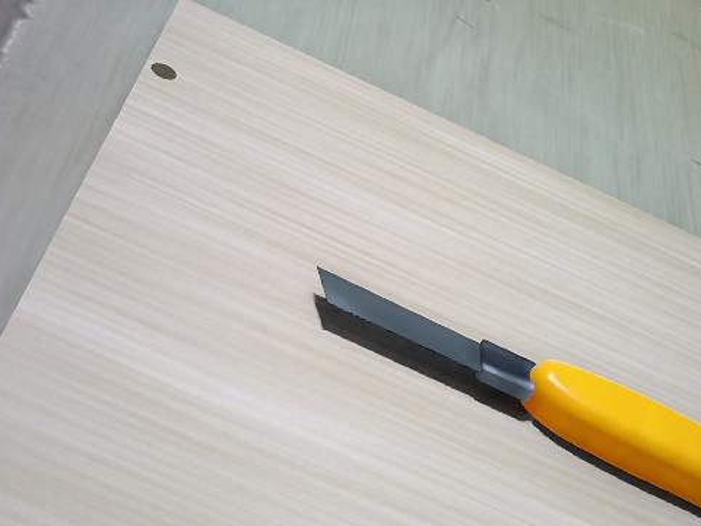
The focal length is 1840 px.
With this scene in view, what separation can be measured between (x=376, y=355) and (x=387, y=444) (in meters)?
0.040

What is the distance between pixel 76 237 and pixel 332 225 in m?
0.100

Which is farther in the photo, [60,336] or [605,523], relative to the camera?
[605,523]

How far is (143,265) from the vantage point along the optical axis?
1.859 feet

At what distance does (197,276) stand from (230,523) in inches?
4.06

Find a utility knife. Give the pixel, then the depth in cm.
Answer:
(624,436), 57.9 cm

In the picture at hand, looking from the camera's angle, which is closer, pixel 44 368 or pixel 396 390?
pixel 44 368

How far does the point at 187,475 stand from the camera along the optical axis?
50.3 centimetres

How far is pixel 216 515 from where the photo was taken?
0.496 m

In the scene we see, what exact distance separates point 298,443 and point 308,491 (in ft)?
0.062

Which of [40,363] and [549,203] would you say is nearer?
[40,363]

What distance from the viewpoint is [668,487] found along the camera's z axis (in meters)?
0.586

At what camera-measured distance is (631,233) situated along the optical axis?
709mm

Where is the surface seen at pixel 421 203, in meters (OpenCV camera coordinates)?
(0.025, -0.021, 0.661)

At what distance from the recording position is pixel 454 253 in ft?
2.117

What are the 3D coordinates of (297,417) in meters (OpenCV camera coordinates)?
(-0.016, 0.045, 0.541)

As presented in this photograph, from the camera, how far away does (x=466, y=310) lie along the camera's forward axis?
2.037 ft

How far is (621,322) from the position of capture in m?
0.656
